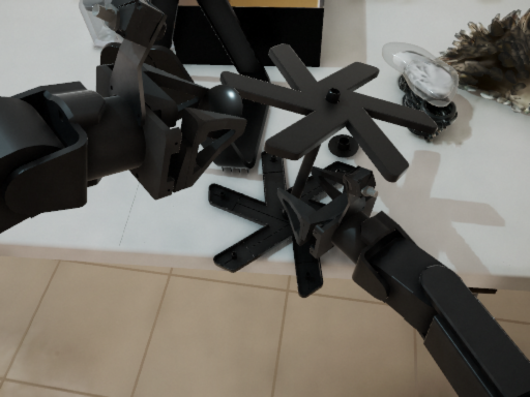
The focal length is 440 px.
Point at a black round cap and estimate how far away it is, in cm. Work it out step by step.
Position in the image: (348, 143)
Edge pixels: (343, 134), (343, 158)
Size in pixels = 158 − 134 = 24 px
True size ≈ 4.0 cm
Distance from the camera = focal length × true size ÷ size in pixels = 440 × 4.0 ÷ 24 = 73.3 cm
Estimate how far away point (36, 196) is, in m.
0.28
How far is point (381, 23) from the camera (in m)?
0.93
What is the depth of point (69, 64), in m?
0.90
